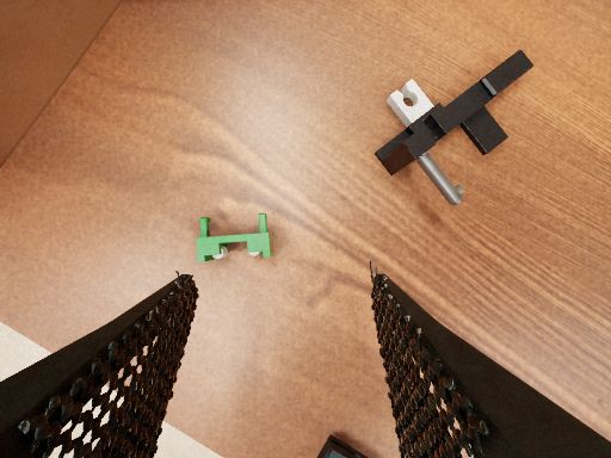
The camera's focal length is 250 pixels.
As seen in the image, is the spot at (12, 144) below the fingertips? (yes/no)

No.

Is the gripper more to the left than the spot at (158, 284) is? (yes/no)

No.

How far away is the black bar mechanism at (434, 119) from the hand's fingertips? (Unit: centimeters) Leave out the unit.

20.9

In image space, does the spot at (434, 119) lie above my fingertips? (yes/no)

Yes.

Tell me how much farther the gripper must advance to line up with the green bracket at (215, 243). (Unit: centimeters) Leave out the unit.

8.3

